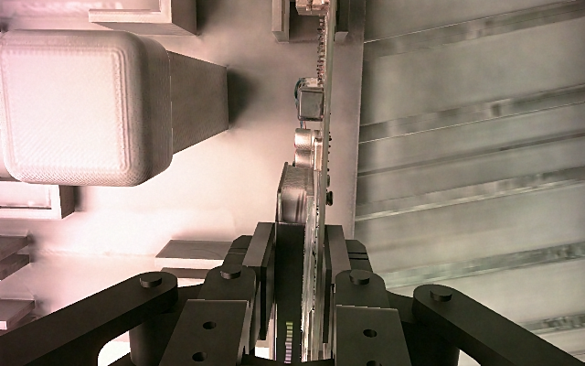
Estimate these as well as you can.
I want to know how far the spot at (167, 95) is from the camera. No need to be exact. 0.10 m.
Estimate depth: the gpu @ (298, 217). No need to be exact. 0.14 m.
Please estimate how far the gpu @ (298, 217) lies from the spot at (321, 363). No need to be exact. 0.06 m.
